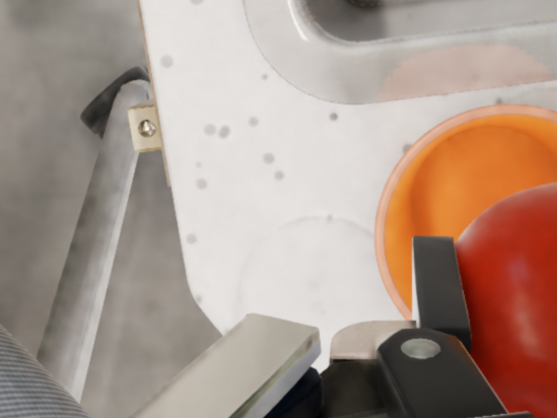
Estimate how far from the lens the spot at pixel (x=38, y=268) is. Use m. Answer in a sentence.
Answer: From the viewpoint of this photo, the spot at pixel (x=38, y=268) is 0.870 m away.
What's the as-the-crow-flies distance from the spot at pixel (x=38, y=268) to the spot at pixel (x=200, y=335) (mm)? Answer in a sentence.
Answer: The distance separating the spot at pixel (x=38, y=268) and the spot at pixel (x=200, y=335) is roughly 147 mm.
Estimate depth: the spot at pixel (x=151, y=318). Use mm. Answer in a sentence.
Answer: In this image, the depth of the spot at pixel (x=151, y=318) is roughly 869 mm.
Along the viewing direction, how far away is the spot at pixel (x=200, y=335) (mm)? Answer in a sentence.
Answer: The spot at pixel (x=200, y=335) sits 868 mm from the camera.
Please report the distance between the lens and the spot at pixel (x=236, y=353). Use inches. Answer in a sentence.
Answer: The spot at pixel (x=236, y=353) sits 4.5 in from the camera.
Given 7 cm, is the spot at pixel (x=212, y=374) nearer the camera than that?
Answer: No.
